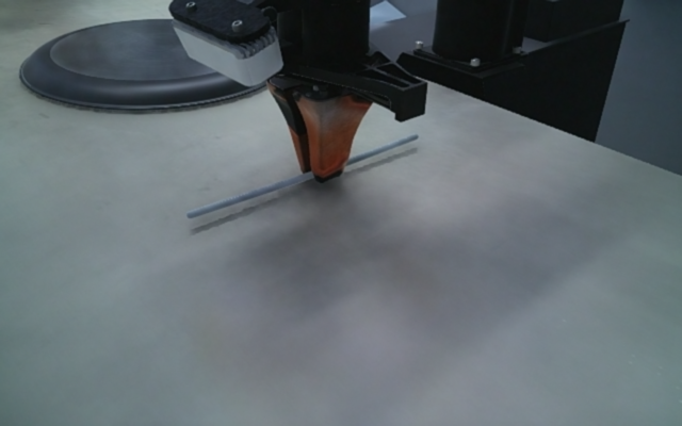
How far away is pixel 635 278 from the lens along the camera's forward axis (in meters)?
0.37

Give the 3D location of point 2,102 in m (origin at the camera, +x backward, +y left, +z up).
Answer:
(-0.558, 0.292, 0.095)

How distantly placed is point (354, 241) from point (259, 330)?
96mm

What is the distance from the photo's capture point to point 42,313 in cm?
32.7

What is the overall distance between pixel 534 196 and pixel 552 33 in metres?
0.75

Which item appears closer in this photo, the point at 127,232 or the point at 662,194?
the point at 127,232

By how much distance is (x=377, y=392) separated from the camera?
0.951ft

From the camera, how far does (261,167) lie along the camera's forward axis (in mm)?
473

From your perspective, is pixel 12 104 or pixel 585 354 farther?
pixel 12 104

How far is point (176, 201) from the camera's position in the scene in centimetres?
42.6

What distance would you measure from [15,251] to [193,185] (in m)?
0.12

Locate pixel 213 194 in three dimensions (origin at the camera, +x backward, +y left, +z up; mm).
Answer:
(-437, 86, 13)

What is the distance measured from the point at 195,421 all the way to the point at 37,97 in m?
0.41

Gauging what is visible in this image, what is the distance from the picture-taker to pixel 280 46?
376 millimetres

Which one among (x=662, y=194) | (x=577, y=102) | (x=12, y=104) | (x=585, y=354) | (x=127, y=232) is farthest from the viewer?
(x=577, y=102)

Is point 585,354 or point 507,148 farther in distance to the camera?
point 507,148

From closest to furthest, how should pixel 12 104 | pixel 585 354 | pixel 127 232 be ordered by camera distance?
pixel 585 354
pixel 127 232
pixel 12 104

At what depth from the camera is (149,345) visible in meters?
0.31

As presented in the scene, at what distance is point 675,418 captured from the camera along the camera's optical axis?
0.28m

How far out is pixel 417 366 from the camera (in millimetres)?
305

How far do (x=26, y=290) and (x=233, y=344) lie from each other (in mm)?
121

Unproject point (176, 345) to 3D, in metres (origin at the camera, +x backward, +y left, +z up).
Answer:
(-0.311, 0.079, -0.064)

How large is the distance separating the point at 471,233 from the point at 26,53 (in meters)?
0.52
